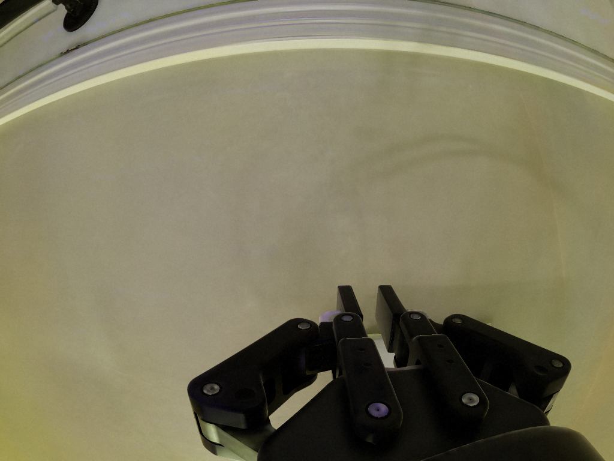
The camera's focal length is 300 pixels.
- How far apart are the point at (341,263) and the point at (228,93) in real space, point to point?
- 7.0 inches.
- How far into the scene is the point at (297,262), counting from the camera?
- 9.7 inches.
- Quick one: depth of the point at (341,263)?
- 9.6 inches.
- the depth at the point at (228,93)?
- 9.6 inches.
